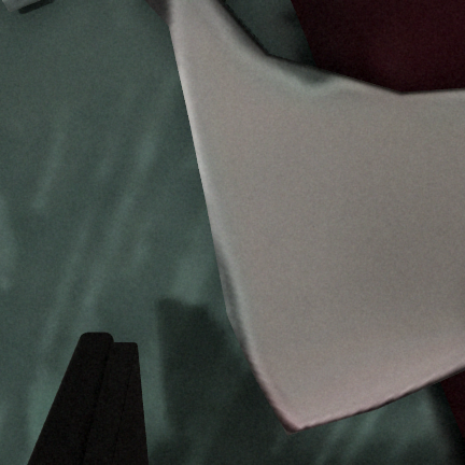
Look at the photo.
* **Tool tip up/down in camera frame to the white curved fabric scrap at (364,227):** up
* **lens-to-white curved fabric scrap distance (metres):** 0.123
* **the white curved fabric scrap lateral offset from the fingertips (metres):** left 0.002
